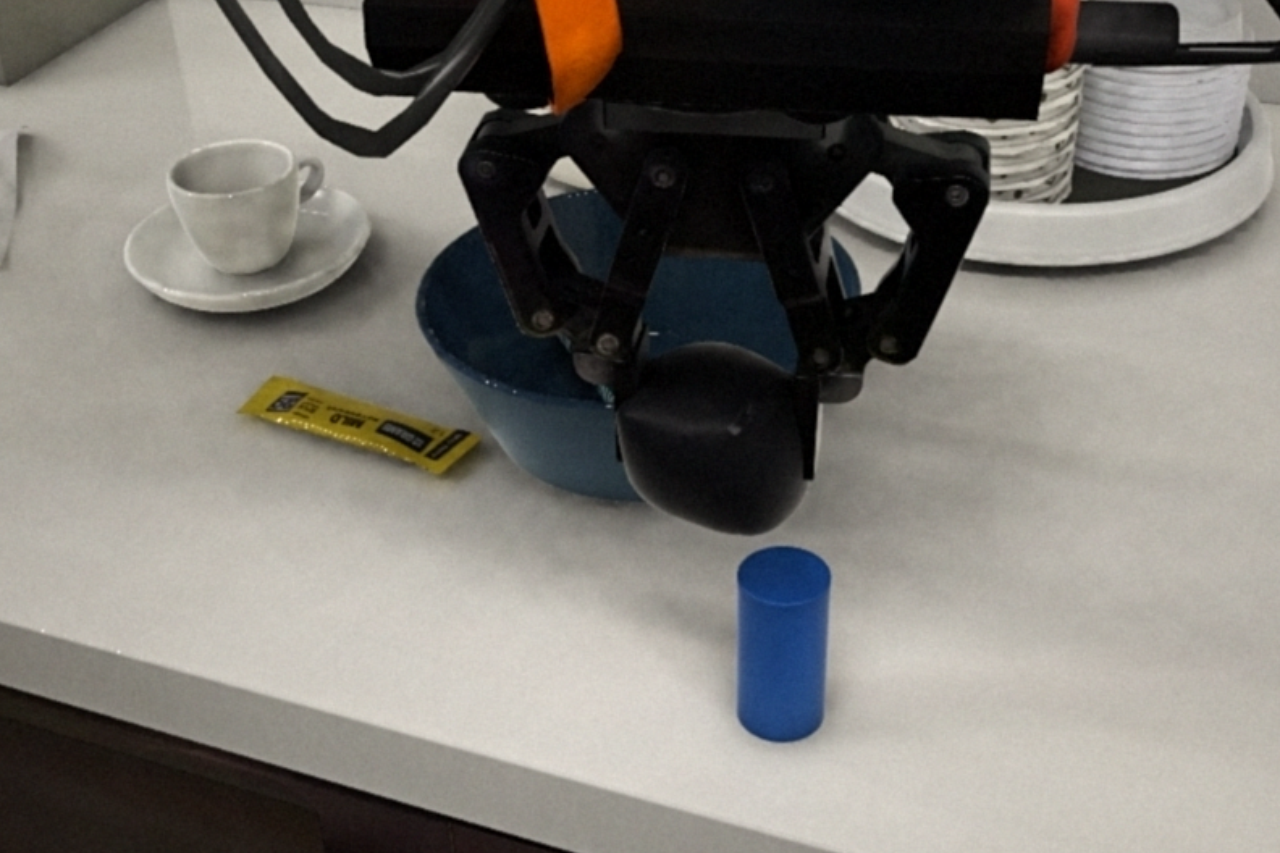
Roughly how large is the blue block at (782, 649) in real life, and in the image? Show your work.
Real span ≈ 6.7 cm
Opposite edges: (782, 742), (784, 546)
Span in the image = √((784 - 782)² + (742 - 546)²) = 196 px
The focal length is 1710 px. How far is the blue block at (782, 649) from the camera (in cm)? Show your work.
Distance from the camera = focal length × real span / span in the image = 1710 × 6.7 / 196 = 58.5 cm
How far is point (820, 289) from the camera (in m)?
0.45
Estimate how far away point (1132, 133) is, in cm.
82.0
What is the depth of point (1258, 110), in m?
0.84
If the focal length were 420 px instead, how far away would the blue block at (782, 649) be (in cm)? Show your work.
Distance from the camera = focal length × real span / span in the image = 420 × 6.7 / 196 = 14.4 cm
